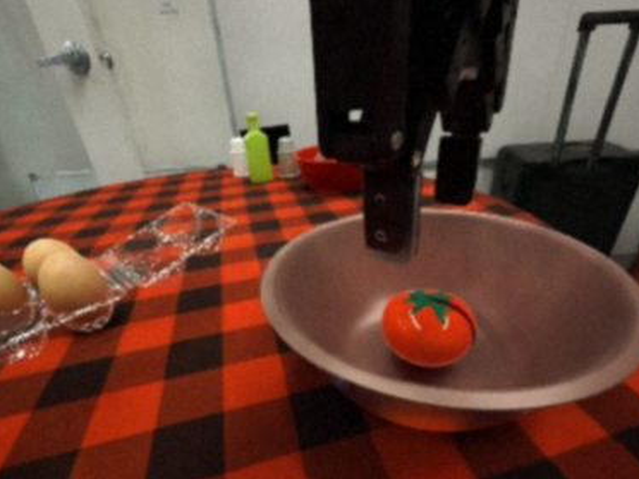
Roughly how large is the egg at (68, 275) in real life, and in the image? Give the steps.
Real size ≈ 4.6 cm
Opposite edges: (58, 252), (83, 308)
Size in the image = √((83 - 58)² + (308 - 252)²) = 61 px
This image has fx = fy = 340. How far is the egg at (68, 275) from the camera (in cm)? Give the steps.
Depth = focal length · real size / size in the image = 340 · 4.6 / 61 = 25.6 cm
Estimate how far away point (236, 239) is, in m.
0.44
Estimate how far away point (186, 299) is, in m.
0.33
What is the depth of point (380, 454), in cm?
18.4
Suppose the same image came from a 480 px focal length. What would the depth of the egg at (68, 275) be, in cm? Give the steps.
Depth = focal length · real size / size in the image = 480 · 4.6 / 61 = 36.2 cm
